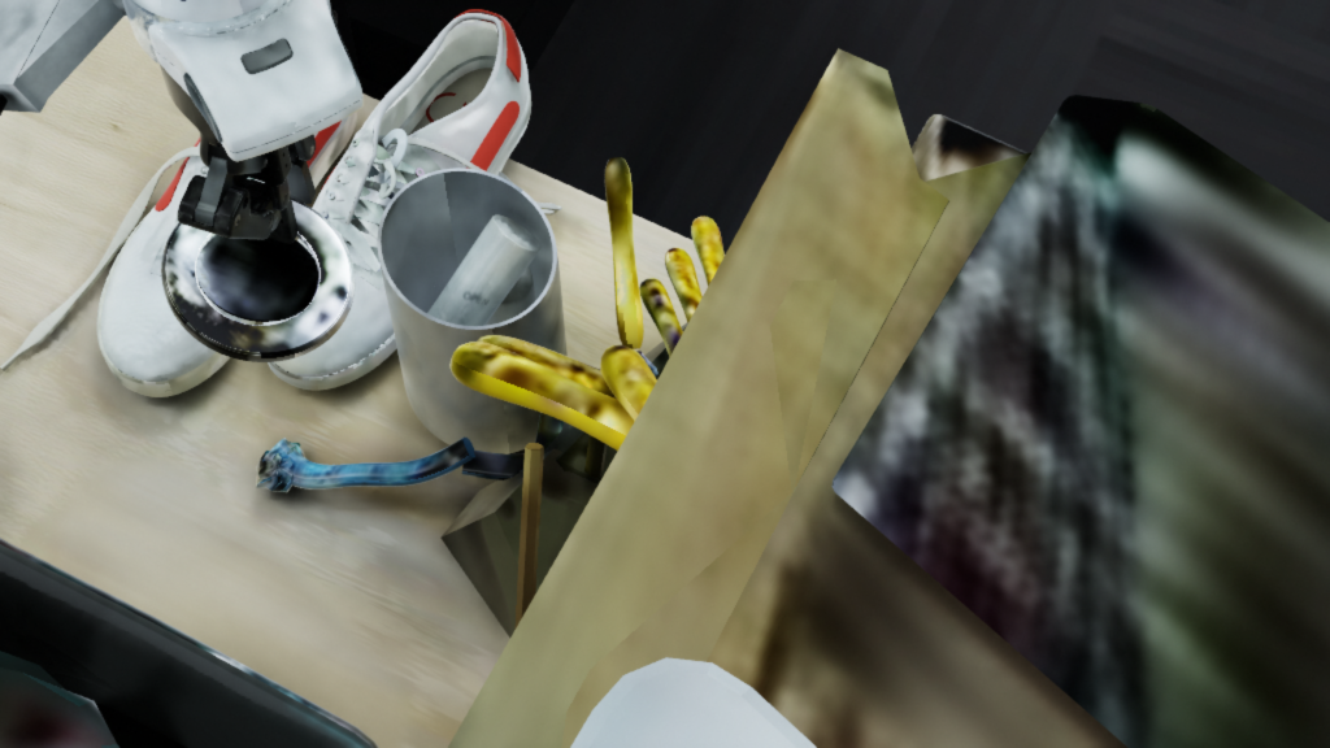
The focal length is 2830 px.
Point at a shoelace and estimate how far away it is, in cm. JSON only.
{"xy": [56, 320], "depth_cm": 161.7}
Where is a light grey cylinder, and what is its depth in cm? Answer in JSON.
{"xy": [487, 265], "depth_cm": 148.6}
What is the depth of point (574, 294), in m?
1.631
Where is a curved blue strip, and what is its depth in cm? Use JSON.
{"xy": [291, 459], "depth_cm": 156.2}
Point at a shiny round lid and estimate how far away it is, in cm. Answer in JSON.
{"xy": [270, 264], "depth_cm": 140.6}
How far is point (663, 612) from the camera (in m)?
1.179
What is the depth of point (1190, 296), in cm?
124.1
